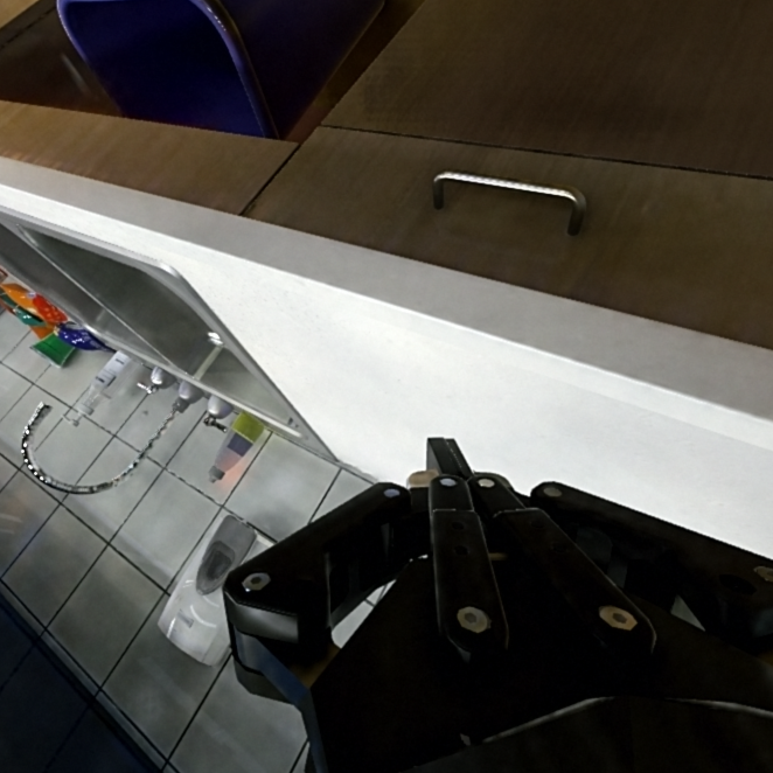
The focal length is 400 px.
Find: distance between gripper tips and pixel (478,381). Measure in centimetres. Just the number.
11.0
